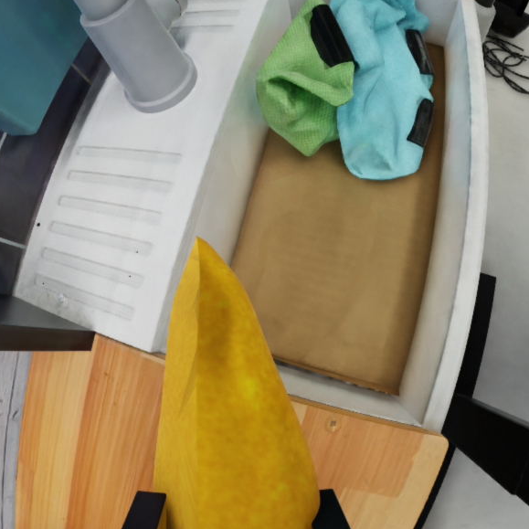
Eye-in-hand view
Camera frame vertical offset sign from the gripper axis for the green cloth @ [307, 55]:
Up
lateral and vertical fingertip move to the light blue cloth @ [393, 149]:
Right by 115 millimeters, up by 146 millimeters
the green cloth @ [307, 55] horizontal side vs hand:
Right
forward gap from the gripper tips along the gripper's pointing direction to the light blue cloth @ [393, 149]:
169 millimeters
